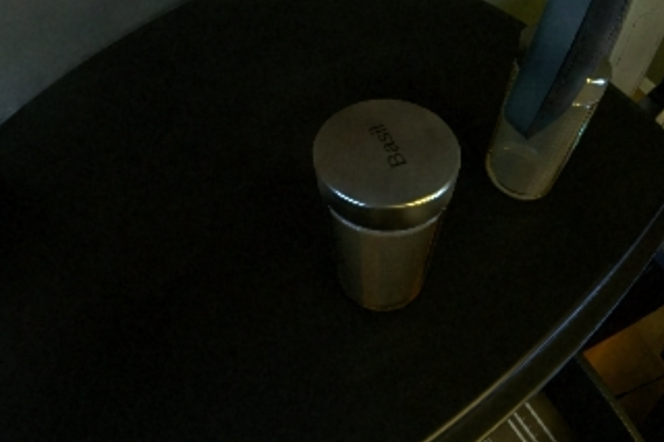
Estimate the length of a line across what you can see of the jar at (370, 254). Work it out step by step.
True size ≈ 3.8 cm
Opposite edges: (332, 253), (433, 257)
Apparent size = √((433 − 332)² + (257 − 253)²) = 101 px
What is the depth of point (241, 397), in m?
0.173
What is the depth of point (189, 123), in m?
0.258
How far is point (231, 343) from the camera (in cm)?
18.5
